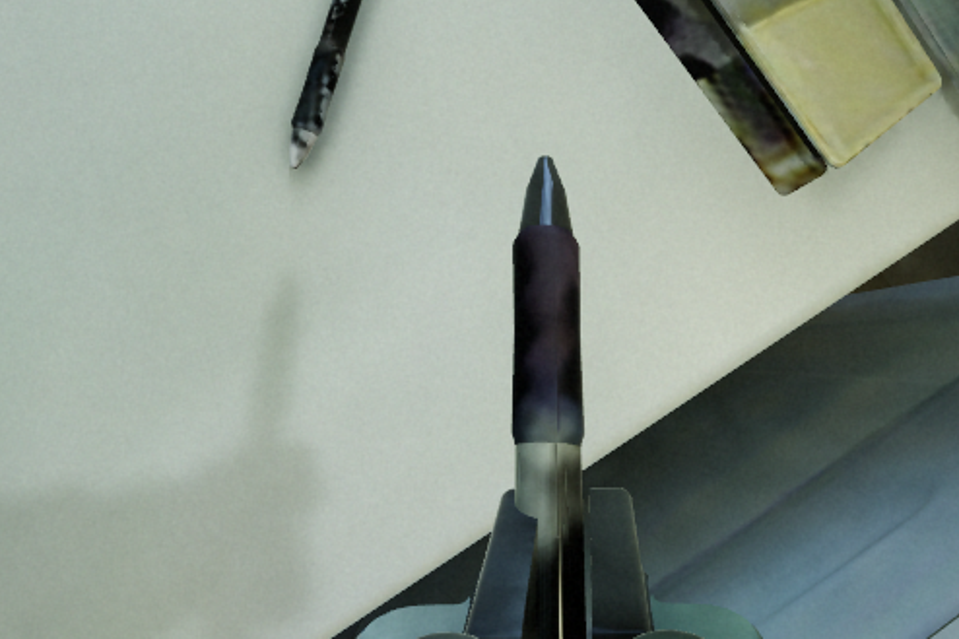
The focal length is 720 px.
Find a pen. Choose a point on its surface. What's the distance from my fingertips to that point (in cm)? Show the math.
Where the fingertips would meet: pixel (564, 548), depth ≈ 11.4 cm
Pen: pixel (536, 455), depth ≈ 10.3 cm
Forward = object depth - fingertip depth = 10.3 - 11.4 = -1.1 cm
Right of the fingertips ≈ -0.4 cm
Down from the fingertips ≈ -1.7 cm
Total distance = √(forward² + right² + down²) = √((-1.1)² + (-0.4)² + (-1.7)²) = 2.1 cm
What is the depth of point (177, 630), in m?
0.256
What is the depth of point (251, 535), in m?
0.262
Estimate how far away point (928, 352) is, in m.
0.521
